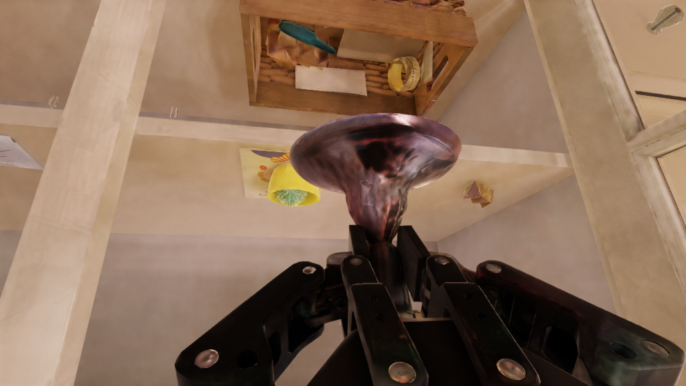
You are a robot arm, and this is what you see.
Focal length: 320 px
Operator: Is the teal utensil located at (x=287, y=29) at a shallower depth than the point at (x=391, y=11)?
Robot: no
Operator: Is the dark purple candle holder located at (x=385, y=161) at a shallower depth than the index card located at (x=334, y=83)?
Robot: yes
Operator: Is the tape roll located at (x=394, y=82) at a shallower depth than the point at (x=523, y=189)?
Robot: no
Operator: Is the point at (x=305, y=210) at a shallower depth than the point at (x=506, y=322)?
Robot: no
